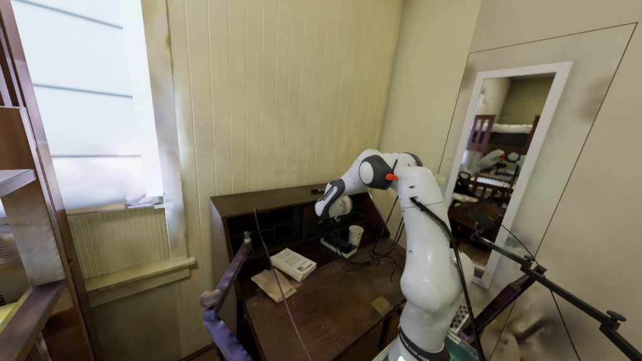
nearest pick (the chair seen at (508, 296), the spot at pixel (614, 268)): the chair seen at (508, 296)
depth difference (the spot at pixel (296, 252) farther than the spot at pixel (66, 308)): 0.502 meters
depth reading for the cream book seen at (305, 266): 0.949 meters
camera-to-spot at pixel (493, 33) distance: 1.179 meters
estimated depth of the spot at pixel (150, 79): 0.814 meters
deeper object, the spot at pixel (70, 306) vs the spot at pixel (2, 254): the spot at pixel (2, 254)
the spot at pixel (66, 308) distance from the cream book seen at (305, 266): 0.745 meters
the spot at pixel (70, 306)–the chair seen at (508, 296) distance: 1.467 meters
